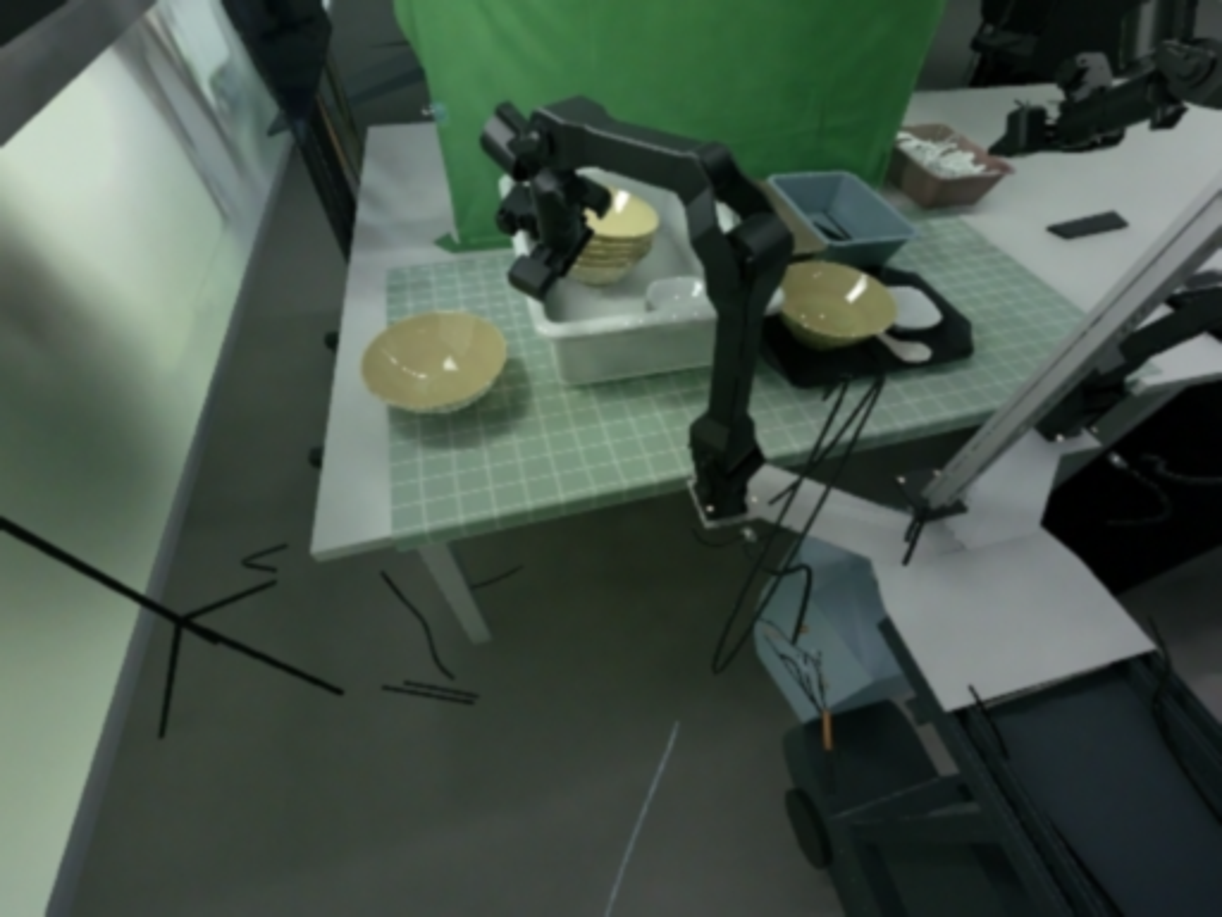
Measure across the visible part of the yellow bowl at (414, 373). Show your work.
Actual size: about 21.8 cm
Opposite edges: (360, 361), (505, 361)
Size in pixels = 505 - 360 = 145 px
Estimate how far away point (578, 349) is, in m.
0.808
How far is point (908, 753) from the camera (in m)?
1.053
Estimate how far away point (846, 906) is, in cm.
99.4
